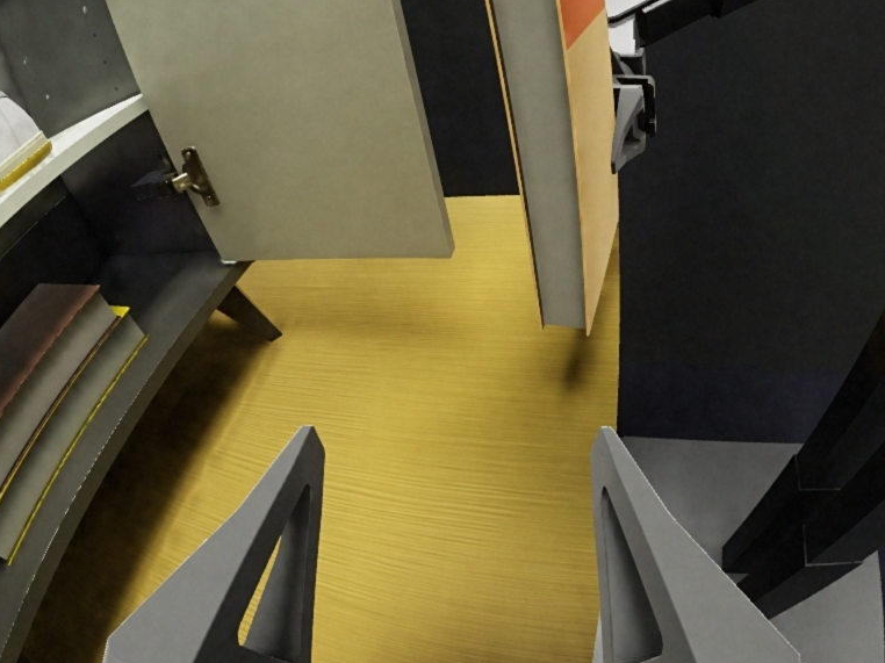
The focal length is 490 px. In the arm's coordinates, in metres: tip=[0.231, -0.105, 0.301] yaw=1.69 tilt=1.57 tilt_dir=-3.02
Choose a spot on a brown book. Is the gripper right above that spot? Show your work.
Brown book: at (13, 403)
Spot straight below the gripper: (525, 616)
Error right in the image ≈ -0.374 m
Error up in the image ≈ 0.070 m
Image right, in the arm's axes = (cos(yaw), sin(yaw)) = (cos(1.69), sin(1.69)) = (-0.119, 0.993)
Image up, in the arm's axes = (-sin(yaw), cos(yaw)) = (-0.993, -0.119)
Move = error right * image right + error up * image up = -0.374 * (-0.119, 0.993) + 0.070 * (-0.993, -0.119) = (-0.025, -0.380) m
New position = tip + move = (0.231, -0.105) + (-0.025, -0.380) = (0.206, -0.485) m
Length of the move = sqrt((-0.025)^2 + (-0.380)^2) = 0.381 m
Lined up (within 0.02 m)? 0.381 >= 0.02, so no
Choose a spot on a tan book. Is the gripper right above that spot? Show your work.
Tan book: at (574, 178)
Spot straight below the gripper: (525, 616)
Error right in the image ≈ 0.057 m
Error up in the image ≈ 0.184 m
Image right, in the arm's axes = (cos(yaw), sin(yaw)) = (cos(1.69), sin(1.69)) = (-0.119, 0.993)
Image up, in the arm's axes = (-sin(yaw), cos(yaw)) = (-0.993, -0.119)
Move = error right * image right + error up * image up = 0.057 * (-0.119, 0.993) + 0.184 * (-0.993, -0.119) = (-0.189, 0.035) m
New position = tip + move = (0.231, -0.105) + (-0.189, 0.035) = (0.042, -0.070) m
Length of the move = sqrt((-0.189)^2 + 0.035^2) = 0.192 m
Lined up (within 0.02 m)? 0.192 >= 0.02, so no
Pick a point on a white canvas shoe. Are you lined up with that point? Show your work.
White canvas shoe: at (14, 153)
Spot straight below the gripper: (525, 616)
Error right in the image ≈ -0.334 m
Error up in the image ≈ 0.189 m
Image right, in the arm's axes = (cos(yaw), sin(yaw)) = (cos(1.69), sin(1.69)) = (-0.119, 0.993)
Image up, in the arm's axes = (-sin(yaw), cos(yaw)) = (-0.993, -0.119)
Move = error right * image right + error up * image up = -0.334 * (-0.119, 0.993) + 0.189 * (-0.993, -0.119) = (-0.148, -0.354) m
New position = tip + move = (0.231, -0.105) + (-0.148, -0.354) = (0.083, -0.459) m
Length of the move = sqrt((-0.148)^2 + (-0.354)^2) = 0.384 m
Lined up (within 0.02 m)? 0.384 >= 0.02, so no
